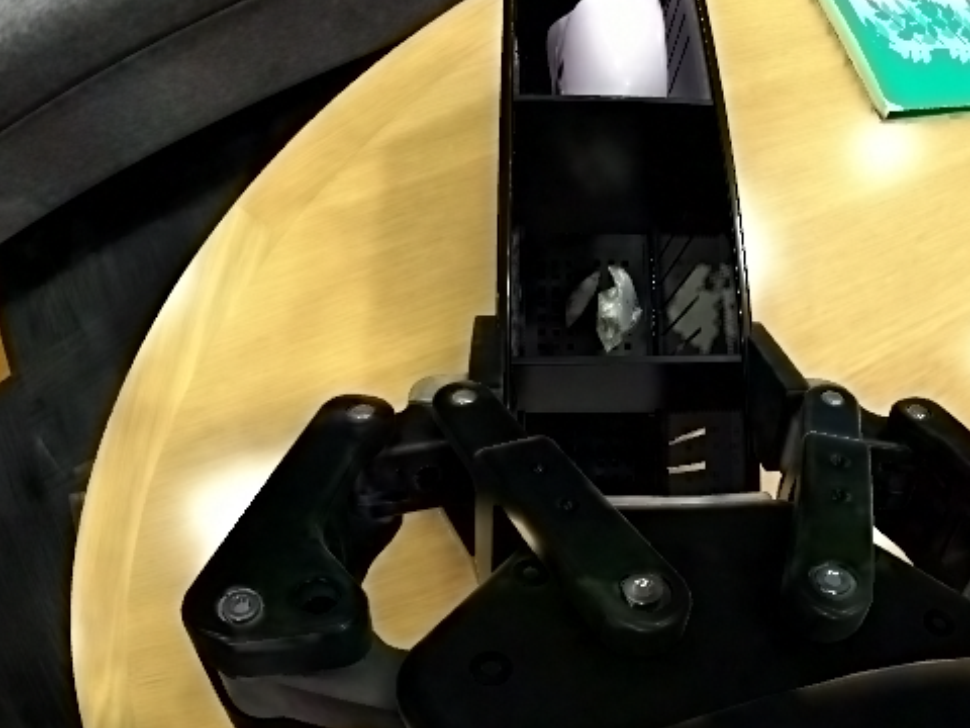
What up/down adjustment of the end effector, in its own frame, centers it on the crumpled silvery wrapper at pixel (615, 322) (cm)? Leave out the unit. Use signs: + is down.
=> 2.9
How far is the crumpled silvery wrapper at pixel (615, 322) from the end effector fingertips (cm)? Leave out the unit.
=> 7.9
